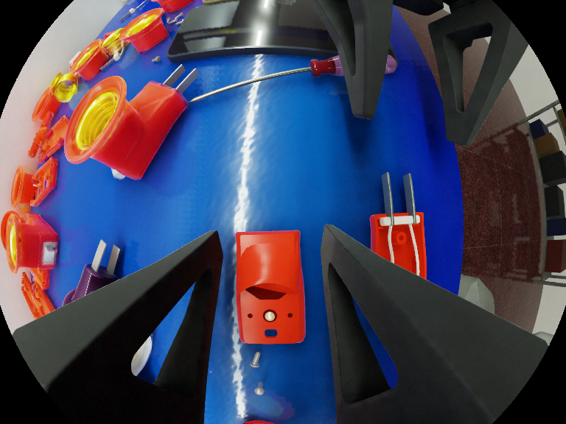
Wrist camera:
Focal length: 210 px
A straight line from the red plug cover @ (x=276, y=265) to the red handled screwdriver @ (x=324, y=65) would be 106 mm long.
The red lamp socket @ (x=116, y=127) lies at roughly 60 mm from the camera.
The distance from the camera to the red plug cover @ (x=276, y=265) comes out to 80 mm.
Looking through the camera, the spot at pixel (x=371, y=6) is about 30 mm away.
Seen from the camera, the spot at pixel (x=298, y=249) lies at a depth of 85 mm.
